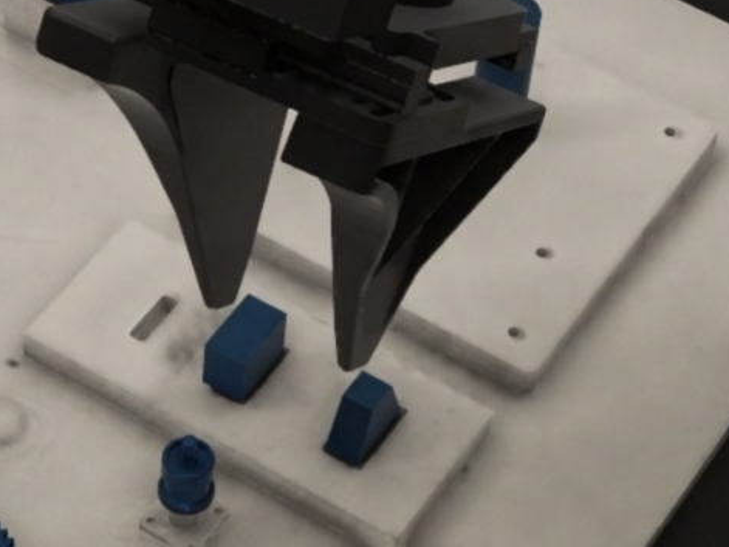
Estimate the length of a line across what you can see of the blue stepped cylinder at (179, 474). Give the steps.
Actual size ~ 1.3 cm
Edges: (160, 474), (213, 474)
Size in the image = 213 - 160 = 53 px
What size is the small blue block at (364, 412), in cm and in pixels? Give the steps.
Actual size ~ 2.2 cm
Edges: (341, 455), (382, 381)
Size in the image = sqrt((382 - 341)**2 + (455 - 381)**2) = 85 px
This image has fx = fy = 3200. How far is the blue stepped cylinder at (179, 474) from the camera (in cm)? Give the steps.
Depth = focal length * actual size / size in the image = 3200 * 1.3 / 53 = 78.5 cm
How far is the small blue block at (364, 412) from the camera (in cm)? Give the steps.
Depth = focal length * actual size / size in the image = 3200 * 2.2 / 85 = 82.8 cm
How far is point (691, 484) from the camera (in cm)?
83.6
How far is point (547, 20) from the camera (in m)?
0.95
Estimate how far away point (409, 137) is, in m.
0.68
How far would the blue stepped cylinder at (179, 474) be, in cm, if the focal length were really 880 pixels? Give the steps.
Depth = focal length * actual size / size in the image = 880 * 1.3 / 53 = 21.6 cm
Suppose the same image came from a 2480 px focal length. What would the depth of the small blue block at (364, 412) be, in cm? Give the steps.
Depth = focal length * actual size / size in the image = 2480 * 2.2 / 85 = 64.2 cm
